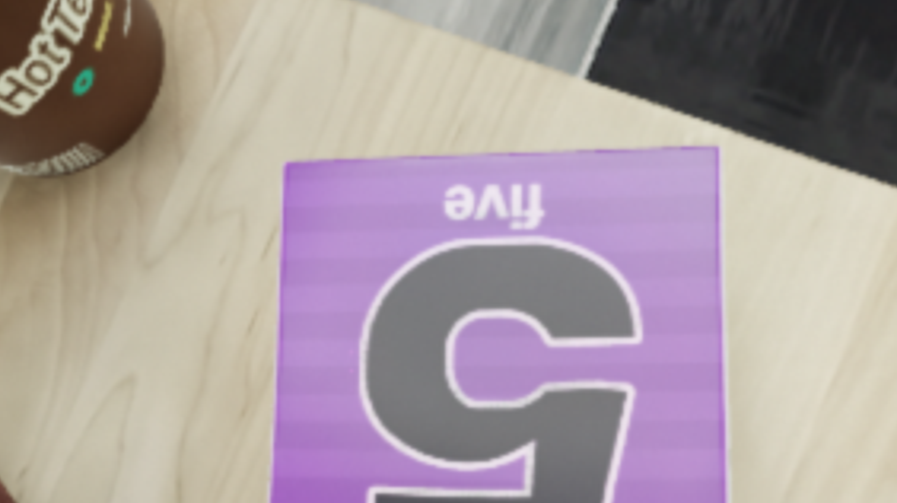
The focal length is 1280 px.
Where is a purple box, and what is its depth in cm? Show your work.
Position in the image: (504, 377)
Edges: (274, 385), (727, 385)
Size in pixels = 727 − 274 = 453 px
Physical size ≈ 7.9 cm
Distance from the camera = focal length × physical size / size in pixels = 1280 × 7.9 / 453 = 22.3 cm
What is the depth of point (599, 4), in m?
1.239
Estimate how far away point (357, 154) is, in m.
0.321
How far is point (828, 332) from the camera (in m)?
0.293
